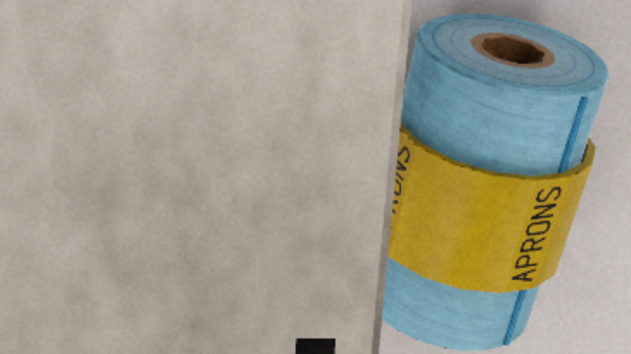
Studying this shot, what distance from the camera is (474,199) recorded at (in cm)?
41.5

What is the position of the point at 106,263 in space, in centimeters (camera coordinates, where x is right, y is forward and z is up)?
(-2.1, 11.8, -0.9)

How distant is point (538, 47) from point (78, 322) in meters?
0.336

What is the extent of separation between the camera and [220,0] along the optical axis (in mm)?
105

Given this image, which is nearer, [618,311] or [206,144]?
[206,144]

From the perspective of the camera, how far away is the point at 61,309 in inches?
4.74

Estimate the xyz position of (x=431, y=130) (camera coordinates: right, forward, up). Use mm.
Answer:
(40, 419, 16)

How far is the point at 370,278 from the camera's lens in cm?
12.2

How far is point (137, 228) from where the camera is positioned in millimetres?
116

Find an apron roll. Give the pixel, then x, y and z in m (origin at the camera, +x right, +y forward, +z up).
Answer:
(457,87), at (0.048, 0.406, 0.030)

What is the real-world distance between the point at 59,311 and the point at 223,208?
0.021 m

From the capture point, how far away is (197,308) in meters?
0.122

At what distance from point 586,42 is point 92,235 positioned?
38.1 centimetres

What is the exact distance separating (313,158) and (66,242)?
2.6 cm

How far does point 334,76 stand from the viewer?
0.361 ft

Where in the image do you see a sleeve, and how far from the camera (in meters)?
[439, 240], 0.426 meters

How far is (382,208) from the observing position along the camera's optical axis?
11.8cm
